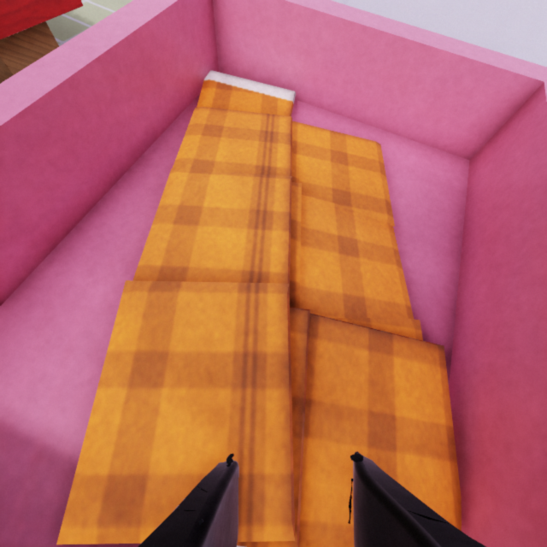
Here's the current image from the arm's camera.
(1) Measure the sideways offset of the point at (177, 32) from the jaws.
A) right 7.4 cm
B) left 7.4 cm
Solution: B
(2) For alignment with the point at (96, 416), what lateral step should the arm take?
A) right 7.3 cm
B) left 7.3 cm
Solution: B
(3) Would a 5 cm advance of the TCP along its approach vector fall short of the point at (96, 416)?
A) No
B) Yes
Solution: A
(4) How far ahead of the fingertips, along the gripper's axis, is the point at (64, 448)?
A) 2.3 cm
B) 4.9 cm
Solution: B
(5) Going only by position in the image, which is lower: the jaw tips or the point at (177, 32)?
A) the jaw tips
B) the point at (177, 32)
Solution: A
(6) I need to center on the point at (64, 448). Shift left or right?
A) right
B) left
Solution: B
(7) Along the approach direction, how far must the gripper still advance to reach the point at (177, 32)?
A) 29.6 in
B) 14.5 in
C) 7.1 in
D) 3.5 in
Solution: D
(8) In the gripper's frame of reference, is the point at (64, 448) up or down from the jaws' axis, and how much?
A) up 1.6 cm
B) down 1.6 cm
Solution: B
